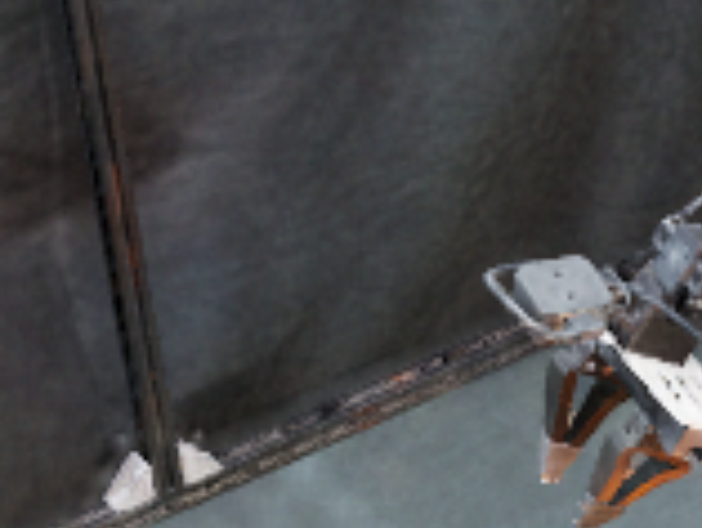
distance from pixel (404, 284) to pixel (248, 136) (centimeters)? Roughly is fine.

17

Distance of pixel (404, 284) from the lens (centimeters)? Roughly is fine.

489

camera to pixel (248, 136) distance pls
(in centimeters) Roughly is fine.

478

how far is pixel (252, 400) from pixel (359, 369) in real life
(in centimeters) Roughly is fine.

8

